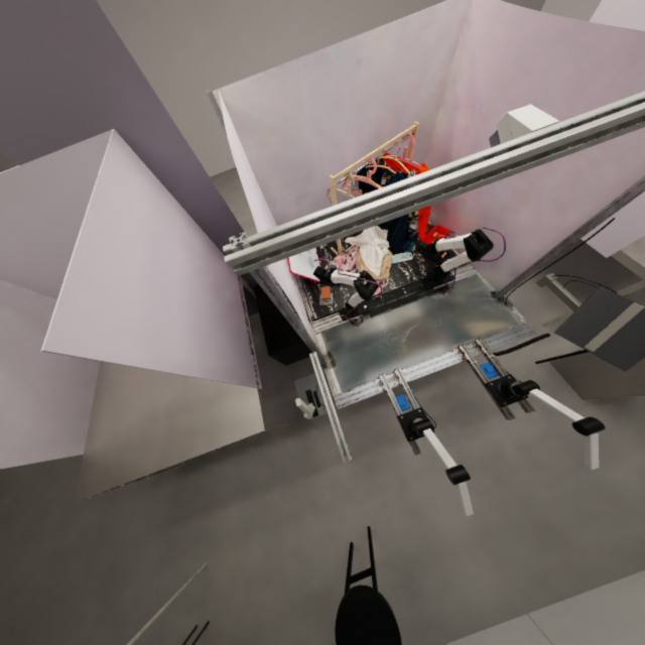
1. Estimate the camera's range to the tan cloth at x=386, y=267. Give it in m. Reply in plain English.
Roughly 1.39 m.
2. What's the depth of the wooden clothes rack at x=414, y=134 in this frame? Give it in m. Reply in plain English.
1.10 m, roughly.
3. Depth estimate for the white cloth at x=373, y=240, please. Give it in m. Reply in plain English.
Approximately 1.38 m.
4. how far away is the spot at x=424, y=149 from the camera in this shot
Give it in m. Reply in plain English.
About 1.34 m.
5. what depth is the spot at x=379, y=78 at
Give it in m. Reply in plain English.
The depth is 0.95 m.
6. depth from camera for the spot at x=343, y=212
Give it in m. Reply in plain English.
0.34 m from the camera.
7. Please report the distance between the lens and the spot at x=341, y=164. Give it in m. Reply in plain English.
I'd say 1.23 m.
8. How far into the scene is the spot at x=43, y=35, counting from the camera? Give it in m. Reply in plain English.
0.63 m, roughly.
